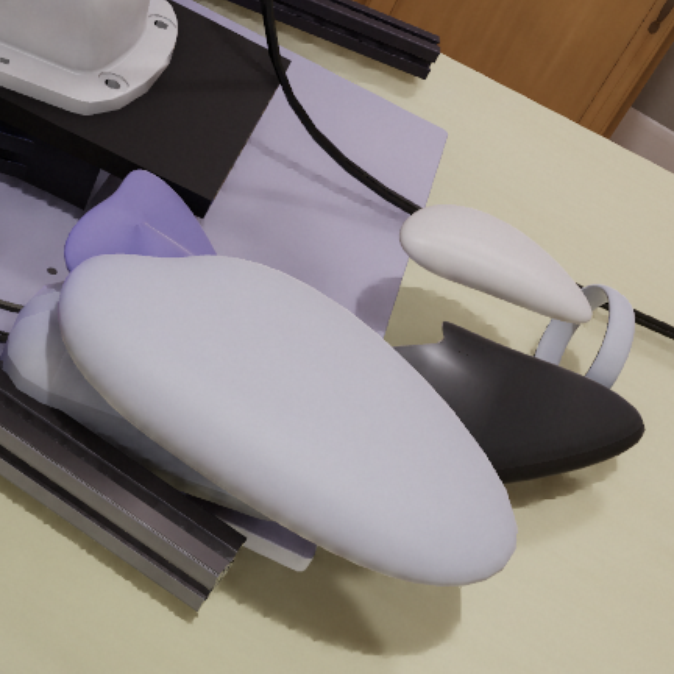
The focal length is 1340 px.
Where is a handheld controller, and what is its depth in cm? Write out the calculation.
Position in the image: (434, 236)
Opposite edges: (407, 219), (628, 356)
Size in pixels = sqrt((628 - 407)^2 + (356 - 219)^2) = 260 px
Physical size: about 14.8 cm
Depth = focal length * physical size / size in pixels = 1340 * 14.8 / 260 = 76.3 cm
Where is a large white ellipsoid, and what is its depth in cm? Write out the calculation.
Position in the image: (281, 364)
Opposite edges: (60, 282), (506, 491)
Size in pixels = sqrt((506 - 60)^2 + (491 - 282)^2) = 493 px
Physical size: about 21.3 cm
Depth = focal length * physical size / size in pixels = 1340 * 21.3 / 493 = 57.9 cm
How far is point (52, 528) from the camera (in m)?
0.57
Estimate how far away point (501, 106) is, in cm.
105.7
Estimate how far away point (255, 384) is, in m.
0.55
